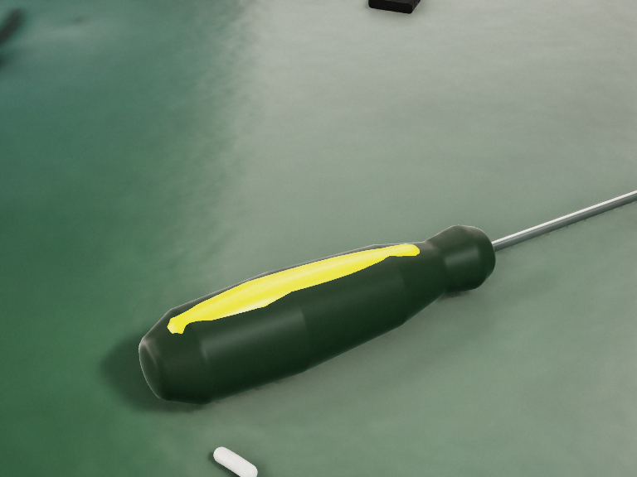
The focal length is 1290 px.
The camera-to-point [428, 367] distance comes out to 307 millimetres.
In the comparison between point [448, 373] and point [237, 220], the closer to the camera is point [448, 373].
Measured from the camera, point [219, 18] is 451 millimetres away.
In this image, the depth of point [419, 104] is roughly 400 millimetres.
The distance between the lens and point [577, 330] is 314 millimetres.
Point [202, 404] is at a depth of 290 millimetres.
